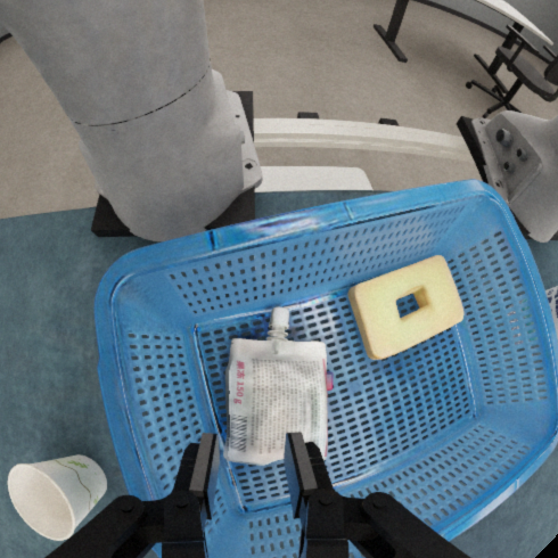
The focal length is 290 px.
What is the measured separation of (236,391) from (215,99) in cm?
22.7

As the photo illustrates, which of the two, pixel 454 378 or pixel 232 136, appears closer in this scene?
pixel 232 136

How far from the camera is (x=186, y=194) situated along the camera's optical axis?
0.707 ft

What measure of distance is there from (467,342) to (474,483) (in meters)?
0.15

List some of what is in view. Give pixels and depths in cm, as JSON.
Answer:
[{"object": "blue plastic basket", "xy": [136, 298], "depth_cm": 17.3}, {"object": "white paper cup", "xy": [41, 499], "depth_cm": 14.3}, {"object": "white pouch", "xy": [264, 395], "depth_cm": 21.5}, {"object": "yellow sponge", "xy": [370, 308], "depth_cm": 24.4}]

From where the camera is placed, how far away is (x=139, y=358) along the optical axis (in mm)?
165

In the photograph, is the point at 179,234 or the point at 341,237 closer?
the point at 341,237

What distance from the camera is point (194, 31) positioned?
4.30 inches

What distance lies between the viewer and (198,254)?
165 mm

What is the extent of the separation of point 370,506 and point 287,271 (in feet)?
0.55

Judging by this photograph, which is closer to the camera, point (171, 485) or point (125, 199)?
point (171, 485)

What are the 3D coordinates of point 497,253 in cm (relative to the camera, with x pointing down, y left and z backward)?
(-1.8, -20.3, -21.5)

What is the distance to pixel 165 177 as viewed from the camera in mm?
188

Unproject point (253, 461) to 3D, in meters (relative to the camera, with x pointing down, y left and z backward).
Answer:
(0.147, 0.016, -0.200)

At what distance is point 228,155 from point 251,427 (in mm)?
219

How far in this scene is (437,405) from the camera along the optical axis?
0.24 meters

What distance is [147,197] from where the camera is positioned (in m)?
0.20

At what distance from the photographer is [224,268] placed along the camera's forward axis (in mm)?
185
